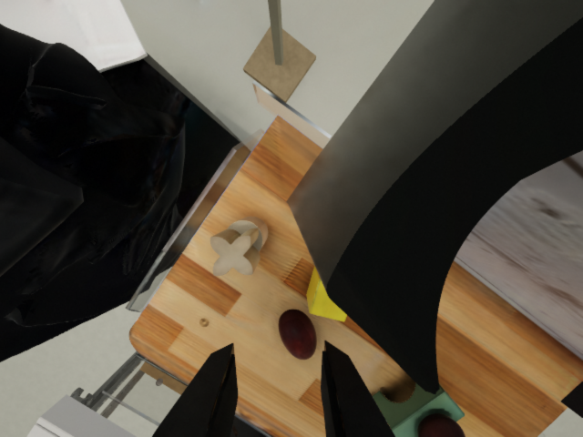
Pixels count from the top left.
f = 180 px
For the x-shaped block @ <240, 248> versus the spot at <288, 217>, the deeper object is the spot at <288, 217>.
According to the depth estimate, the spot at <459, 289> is 17.0 centimeters from the camera.
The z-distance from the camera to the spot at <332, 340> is 17.6 centimeters.
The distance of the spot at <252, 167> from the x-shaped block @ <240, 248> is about 7.8 centimeters.
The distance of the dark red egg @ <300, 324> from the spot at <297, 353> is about 2.5 centimeters.
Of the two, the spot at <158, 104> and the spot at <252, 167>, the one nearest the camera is the spot at <252, 167>.
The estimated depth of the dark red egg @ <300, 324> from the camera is 16.2 centimeters.
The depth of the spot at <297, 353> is 16.1 centimeters.
